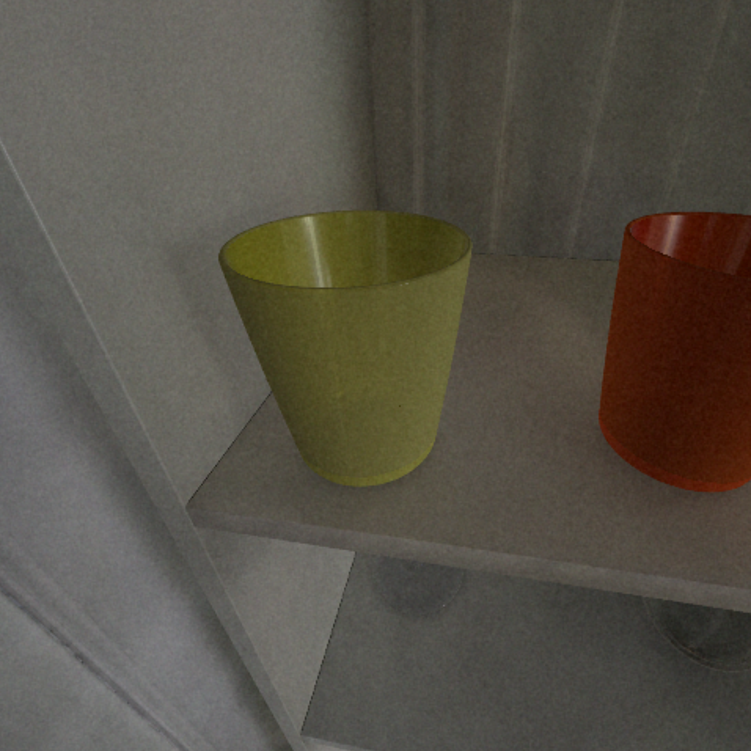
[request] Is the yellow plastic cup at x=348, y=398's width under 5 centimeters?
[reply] Nope
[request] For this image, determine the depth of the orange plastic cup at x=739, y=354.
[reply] Around 10.8 centimeters
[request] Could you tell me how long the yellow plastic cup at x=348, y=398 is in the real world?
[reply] Around 9.8 centimeters
